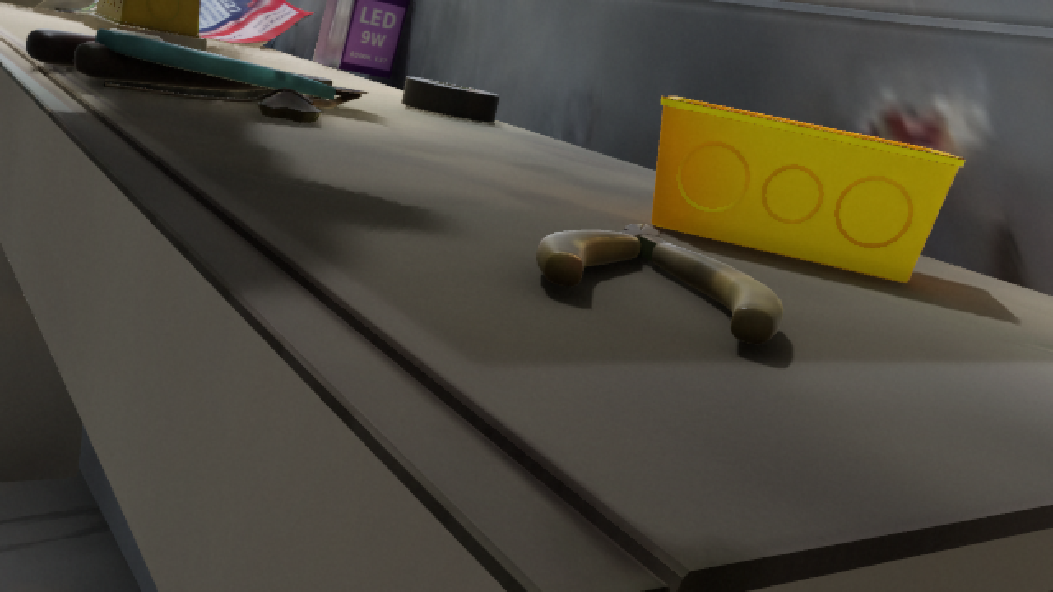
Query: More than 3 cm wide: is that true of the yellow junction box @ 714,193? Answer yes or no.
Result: Yes
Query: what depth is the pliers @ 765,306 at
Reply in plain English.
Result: From where the picture was taken, the pliers @ 765,306 is about 22.5 cm away.
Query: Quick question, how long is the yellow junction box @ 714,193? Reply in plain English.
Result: The true length of the yellow junction box @ 714,193, not its pixel size, is 9.9 cm.
